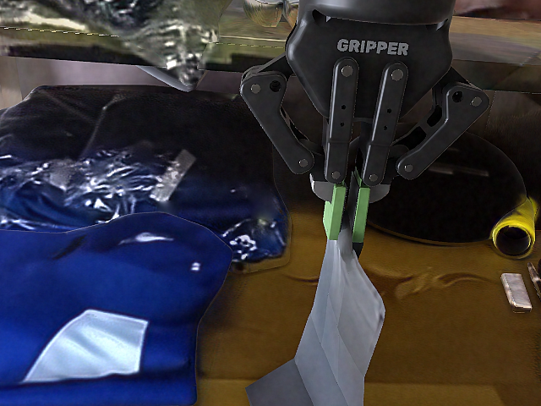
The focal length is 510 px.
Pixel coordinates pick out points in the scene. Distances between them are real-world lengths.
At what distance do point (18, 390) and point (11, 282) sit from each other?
103 mm

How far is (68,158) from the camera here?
1.938 ft

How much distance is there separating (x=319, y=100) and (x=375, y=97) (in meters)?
0.03

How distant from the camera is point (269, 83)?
0.26 m

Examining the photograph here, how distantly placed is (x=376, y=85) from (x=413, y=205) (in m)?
0.39

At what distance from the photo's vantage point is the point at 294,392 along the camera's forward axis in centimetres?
38.7

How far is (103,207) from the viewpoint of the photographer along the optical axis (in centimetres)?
56.5

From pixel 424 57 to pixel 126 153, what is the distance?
430 mm

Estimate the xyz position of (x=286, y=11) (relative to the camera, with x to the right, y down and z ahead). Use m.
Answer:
(0.015, -0.186, 0.496)

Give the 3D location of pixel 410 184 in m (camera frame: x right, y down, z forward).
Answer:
(0.174, -0.023, 0.635)

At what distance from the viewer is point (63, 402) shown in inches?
14.63

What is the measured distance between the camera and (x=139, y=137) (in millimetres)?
632

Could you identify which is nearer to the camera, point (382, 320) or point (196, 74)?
point (382, 320)

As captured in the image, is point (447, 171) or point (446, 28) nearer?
point (446, 28)

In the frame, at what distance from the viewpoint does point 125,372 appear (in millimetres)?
384

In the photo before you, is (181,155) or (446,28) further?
(181,155)

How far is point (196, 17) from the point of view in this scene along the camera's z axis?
43.4 cm
